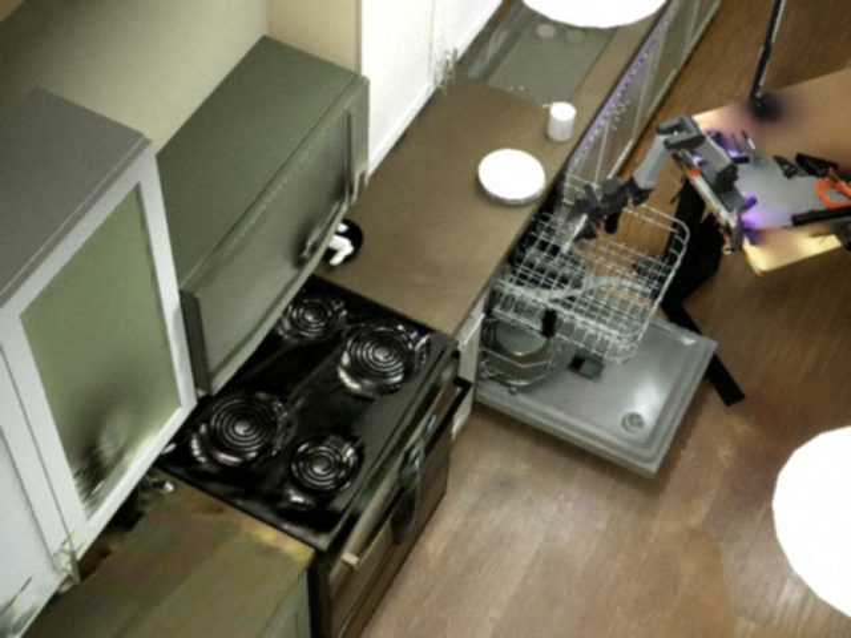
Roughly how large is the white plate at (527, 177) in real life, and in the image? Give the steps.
True span ≈ 20.3 cm
Opposite edges: (478, 174), (543, 174)
Span in pixels = 543 - 478 = 65 px
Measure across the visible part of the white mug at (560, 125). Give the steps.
True span ≈ 12.0 cm
Opposite edges: (559, 140), (563, 102)
Span in pixels = sqrt((563 - 559)^2 + (140 - 102)^2) = 38 px
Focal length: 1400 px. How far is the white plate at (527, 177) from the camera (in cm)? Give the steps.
Depth = focal length * true span / span in pixels = 1400 * 20.3 / 65 = 437.2 cm
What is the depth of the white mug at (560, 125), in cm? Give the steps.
Depth = focal length * true span / span in pixels = 1400 * 12.0 / 38 = 442.1 cm
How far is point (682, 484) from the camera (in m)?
4.790
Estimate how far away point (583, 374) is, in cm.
479.4
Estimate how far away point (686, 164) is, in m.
4.567
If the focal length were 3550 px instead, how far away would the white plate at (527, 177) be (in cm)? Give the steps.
Depth = focal length * true span / span in pixels = 3550 * 20.3 / 65 = 1108.7 cm
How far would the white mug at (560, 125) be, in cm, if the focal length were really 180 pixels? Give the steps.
Depth = focal length * true span / span in pixels = 180 * 12.0 / 38 = 56.8 cm
